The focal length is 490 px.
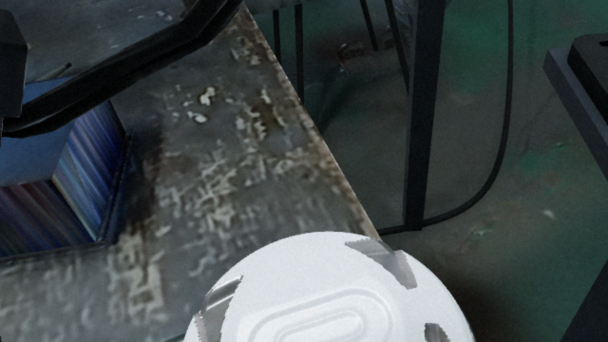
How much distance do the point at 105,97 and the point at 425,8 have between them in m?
0.760

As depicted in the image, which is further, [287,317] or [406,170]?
[406,170]

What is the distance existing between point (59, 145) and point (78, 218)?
1.21 inches

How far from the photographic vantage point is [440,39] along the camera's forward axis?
80.3cm

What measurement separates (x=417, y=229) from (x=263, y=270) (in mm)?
1074

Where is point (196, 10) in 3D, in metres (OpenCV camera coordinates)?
(-0.016, -0.024, 0.074)

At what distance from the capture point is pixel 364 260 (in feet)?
0.445

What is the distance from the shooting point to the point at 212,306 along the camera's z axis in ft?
0.458

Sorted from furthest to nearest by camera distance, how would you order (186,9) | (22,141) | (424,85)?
1. (424,85)
2. (186,9)
3. (22,141)

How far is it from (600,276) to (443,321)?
0.583ft

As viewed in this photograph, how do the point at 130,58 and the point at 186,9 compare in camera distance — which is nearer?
the point at 130,58

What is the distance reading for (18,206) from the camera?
191 millimetres

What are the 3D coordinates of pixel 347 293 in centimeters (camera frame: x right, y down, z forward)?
(1.1, 3.2, 12.8)

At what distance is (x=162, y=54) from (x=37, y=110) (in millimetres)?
21

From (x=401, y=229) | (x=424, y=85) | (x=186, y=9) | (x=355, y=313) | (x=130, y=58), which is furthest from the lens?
(x=401, y=229)

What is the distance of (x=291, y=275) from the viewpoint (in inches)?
5.32

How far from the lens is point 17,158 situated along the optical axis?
0.638ft

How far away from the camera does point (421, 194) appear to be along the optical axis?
3.528 feet

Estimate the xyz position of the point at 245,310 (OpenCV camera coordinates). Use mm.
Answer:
(-15, 36, 127)

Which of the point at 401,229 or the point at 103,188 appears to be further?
the point at 401,229

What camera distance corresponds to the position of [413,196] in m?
1.080

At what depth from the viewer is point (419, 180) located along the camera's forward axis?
104.3 cm

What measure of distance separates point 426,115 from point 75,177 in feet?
2.601
